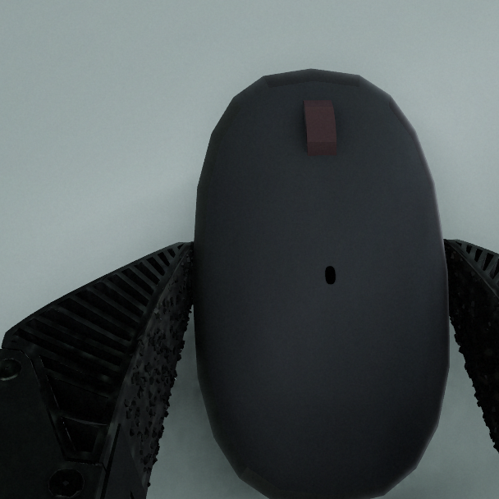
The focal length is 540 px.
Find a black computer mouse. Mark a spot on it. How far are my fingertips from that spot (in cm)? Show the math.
Where the fingertips would meet: at (315, 240), depth ≈ 13.8 cm
Black computer mouse: at (364, 348), depth ≈ 10.0 cm
Ahead = object depth − fingertip depth = 10.0 − 13.8 = -3.8 cm
Right of the fingertips ≈ 0.6 cm
Down from the fingertips ≈ 1.7 cm
Distance = √(ahead² + right² + down²) = √((-3.8)² + 0.6² + 1.7²) = 4.2 cm
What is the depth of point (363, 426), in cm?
9.7
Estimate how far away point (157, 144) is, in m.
0.179
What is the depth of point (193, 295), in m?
0.118
